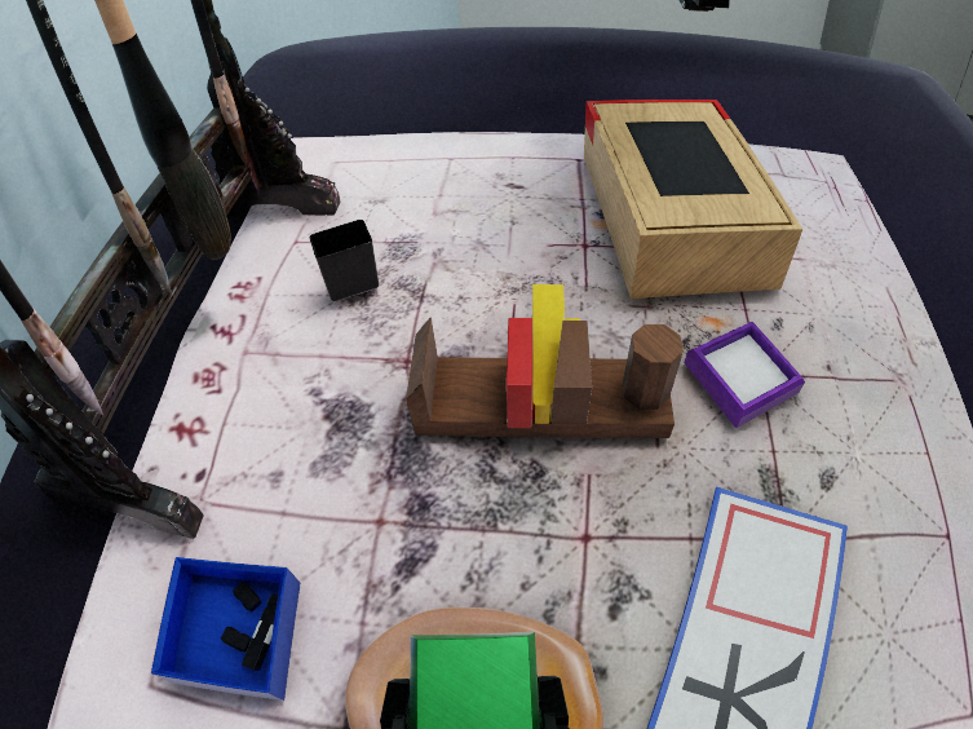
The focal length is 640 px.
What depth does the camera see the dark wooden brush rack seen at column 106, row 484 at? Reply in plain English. In this image, the depth of the dark wooden brush rack seen at column 106, row 484 is roughly 0.284 m.
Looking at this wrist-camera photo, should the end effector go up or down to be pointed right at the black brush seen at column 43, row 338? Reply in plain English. The gripper, to aim squarely at the black brush seen at column 43, row 338, must move in the image up.
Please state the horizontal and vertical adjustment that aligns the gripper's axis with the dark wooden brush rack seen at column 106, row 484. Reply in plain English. Along its own axes, the gripper should go toward the dark wooden brush rack seen at column 106, row 484 by 0.184 m to the left and 0.024 m up.
